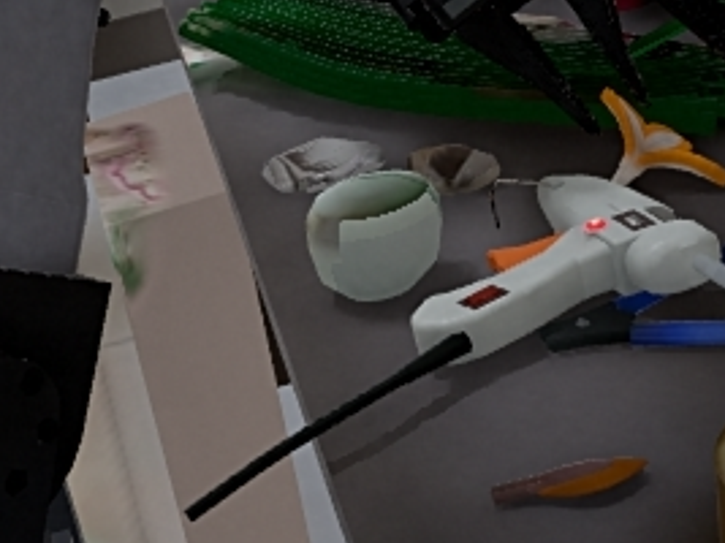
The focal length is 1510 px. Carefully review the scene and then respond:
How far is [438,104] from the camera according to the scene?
2.568 feet

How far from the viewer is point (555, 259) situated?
59.1cm

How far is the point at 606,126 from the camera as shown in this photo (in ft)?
2.456

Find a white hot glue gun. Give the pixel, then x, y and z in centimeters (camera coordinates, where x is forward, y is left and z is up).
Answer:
(544, 278), at (58.0, -6.8, -0.3)

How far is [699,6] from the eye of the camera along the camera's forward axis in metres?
0.648

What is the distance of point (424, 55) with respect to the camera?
2.681 ft

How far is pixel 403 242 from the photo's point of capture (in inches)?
24.19

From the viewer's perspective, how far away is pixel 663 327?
0.570m

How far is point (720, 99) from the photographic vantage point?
2.425ft
